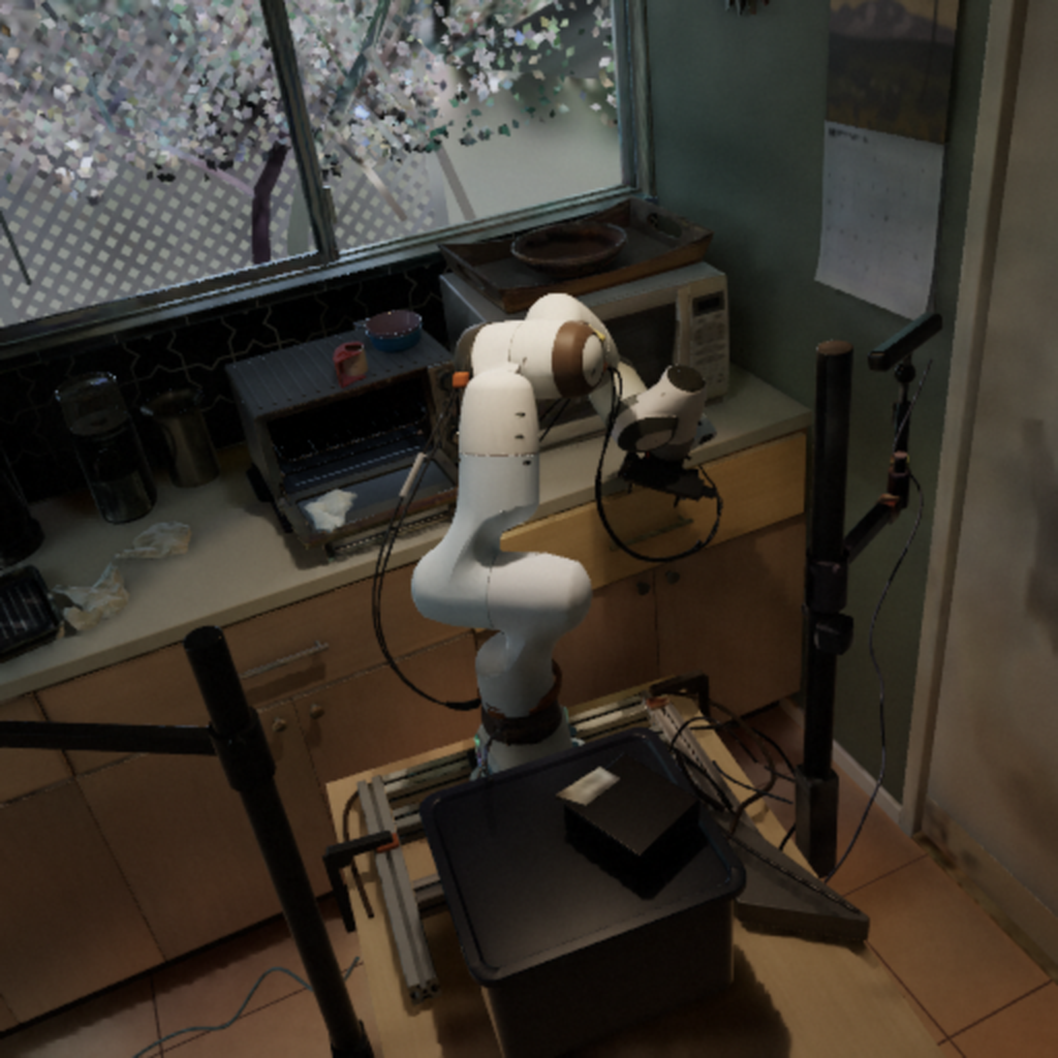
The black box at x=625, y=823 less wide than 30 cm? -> Yes
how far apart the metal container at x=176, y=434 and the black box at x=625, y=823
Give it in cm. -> 141 cm
